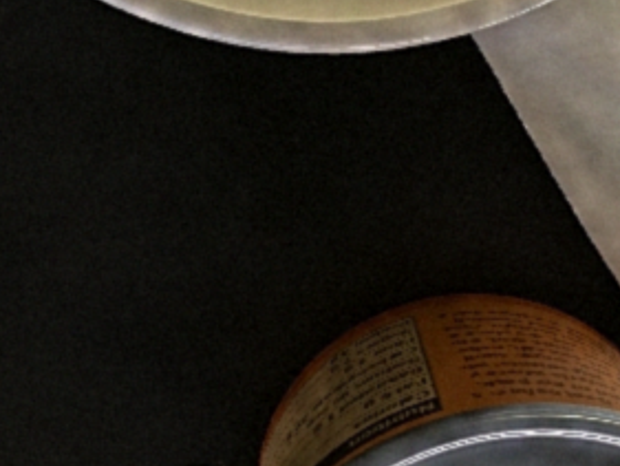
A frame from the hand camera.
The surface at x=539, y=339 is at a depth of 15.8 cm.
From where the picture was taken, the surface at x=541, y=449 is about 12.4 cm away.
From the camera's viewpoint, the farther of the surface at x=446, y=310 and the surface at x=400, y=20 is the surface at x=446, y=310.
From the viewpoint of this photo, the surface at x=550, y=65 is 16.7 cm away.
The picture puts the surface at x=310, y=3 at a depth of 12.1 cm.
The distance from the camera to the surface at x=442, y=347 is 15.5 cm.
